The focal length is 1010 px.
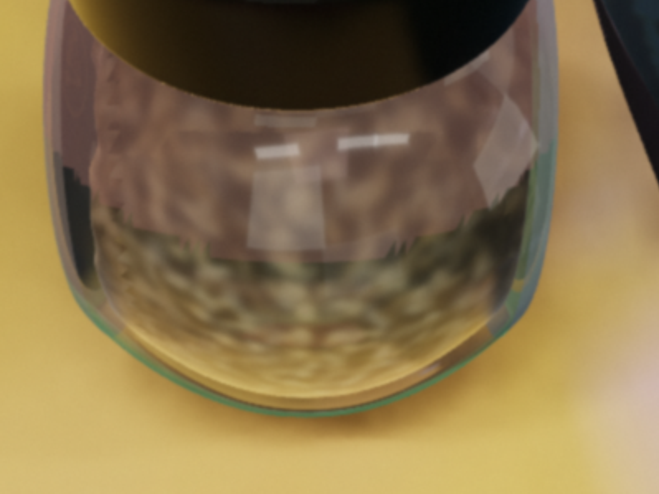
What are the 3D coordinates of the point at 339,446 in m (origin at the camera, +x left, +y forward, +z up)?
(-0.002, 0.184, -0.036)

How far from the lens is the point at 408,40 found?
112 mm

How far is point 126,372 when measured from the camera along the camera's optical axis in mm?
192

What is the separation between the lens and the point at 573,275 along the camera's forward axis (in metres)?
0.203

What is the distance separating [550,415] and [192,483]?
0.067m

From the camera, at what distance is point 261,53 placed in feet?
0.363

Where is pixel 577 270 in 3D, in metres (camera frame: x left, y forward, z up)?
(-0.050, 0.204, -0.005)

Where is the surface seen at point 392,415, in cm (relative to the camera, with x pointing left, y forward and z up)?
(-1.2, 18.7, -3.1)

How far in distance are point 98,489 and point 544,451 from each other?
8.0 cm

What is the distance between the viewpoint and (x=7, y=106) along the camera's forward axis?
0.227m

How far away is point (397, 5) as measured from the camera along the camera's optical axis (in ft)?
0.351

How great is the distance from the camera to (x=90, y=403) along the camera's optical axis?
18.9 cm

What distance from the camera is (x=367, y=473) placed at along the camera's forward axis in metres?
0.181

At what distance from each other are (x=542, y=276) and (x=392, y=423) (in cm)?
4.4

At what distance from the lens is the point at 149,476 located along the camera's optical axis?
0.181m
